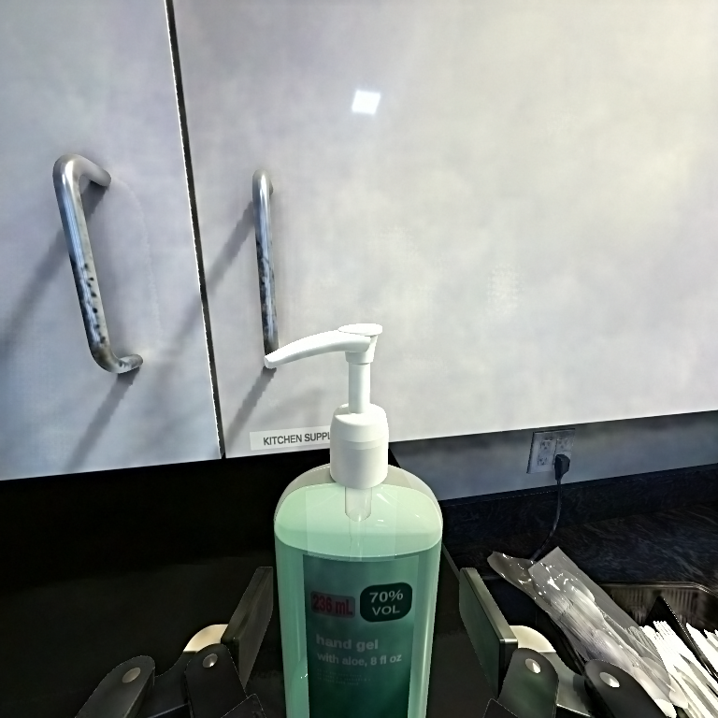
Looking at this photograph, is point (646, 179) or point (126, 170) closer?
point (126, 170)

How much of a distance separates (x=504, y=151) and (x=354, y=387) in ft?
0.637

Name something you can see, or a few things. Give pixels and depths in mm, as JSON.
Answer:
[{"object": "disposable fork", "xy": [678, 660], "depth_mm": 404}, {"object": "hand sanitizer", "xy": [344, 583], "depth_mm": 109}]

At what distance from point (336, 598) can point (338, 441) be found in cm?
6.3

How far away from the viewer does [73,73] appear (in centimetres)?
13.8

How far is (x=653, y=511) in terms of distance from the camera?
0.758 metres

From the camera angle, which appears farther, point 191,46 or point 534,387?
point 534,387

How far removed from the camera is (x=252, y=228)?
16.7 centimetres

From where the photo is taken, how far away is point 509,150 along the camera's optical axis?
0.609 feet

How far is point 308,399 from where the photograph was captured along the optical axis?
19.7 centimetres

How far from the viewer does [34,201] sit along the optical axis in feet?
0.478

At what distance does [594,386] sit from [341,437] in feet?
0.826

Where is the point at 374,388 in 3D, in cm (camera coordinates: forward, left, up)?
(20.5, -1.1, -2.2)

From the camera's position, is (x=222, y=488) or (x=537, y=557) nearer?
(x=222, y=488)

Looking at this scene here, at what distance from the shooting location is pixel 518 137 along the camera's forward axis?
185 mm

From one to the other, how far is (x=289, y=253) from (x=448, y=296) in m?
0.113

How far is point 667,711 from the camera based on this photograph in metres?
0.347

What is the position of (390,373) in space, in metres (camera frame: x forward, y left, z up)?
(0.205, -0.023, -0.011)
